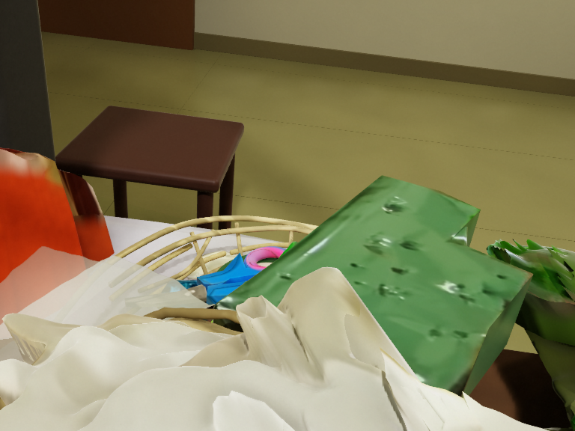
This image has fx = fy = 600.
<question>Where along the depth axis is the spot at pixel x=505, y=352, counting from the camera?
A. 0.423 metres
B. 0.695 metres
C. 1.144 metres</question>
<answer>A.</answer>
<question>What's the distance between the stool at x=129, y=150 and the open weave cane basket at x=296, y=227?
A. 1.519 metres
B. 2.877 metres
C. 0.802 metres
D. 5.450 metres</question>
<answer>C.</answer>
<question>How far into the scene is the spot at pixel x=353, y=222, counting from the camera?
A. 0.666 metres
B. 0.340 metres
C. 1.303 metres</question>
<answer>B.</answer>
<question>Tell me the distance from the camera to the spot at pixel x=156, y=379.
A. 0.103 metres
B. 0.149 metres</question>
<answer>B.</answer>
